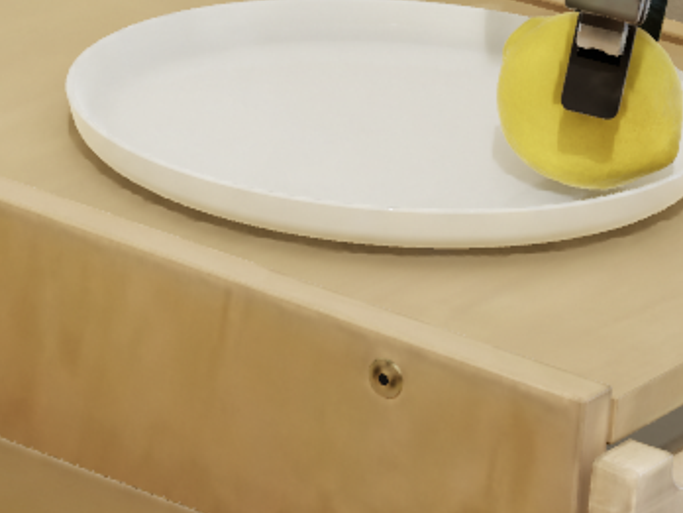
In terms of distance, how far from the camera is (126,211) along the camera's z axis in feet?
4.077

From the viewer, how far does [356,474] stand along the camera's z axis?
45.80 inches

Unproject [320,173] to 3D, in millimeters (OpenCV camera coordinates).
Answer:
(-8, -32, 1273)

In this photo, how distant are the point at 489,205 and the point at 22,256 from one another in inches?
7.02

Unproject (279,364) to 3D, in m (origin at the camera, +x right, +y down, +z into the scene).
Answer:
(-0.022, 0.038, 1.172)

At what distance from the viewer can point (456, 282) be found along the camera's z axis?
1.197 m

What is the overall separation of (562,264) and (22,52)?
1.002 ft

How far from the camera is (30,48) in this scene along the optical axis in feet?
4.654

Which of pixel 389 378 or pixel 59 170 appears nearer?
pixel 389 378

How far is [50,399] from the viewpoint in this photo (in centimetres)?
124.7

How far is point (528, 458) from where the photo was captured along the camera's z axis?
3.656 feet

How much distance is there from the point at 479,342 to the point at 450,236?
8.3 centimetres

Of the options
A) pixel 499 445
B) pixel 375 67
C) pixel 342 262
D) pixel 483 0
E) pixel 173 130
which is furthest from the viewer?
pixel 483 0

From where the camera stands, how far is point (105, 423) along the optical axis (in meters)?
1.233

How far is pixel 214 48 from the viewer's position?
141.1 cm

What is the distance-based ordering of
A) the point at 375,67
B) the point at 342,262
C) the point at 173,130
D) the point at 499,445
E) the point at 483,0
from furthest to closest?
the point at 483,0, the point at 375,67, the point at 173,130, the point at 342,262, the point at 499,445

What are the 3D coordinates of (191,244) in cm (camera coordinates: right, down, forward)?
(-5.5, -0.4, 120.3)

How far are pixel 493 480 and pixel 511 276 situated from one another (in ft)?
0.349

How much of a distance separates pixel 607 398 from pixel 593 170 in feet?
0.531

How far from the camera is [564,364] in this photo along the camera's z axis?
1132mm

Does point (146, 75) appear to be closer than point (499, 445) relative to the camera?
No

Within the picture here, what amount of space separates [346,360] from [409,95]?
0.242 m

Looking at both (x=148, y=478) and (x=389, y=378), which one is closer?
(x=389, y=378)
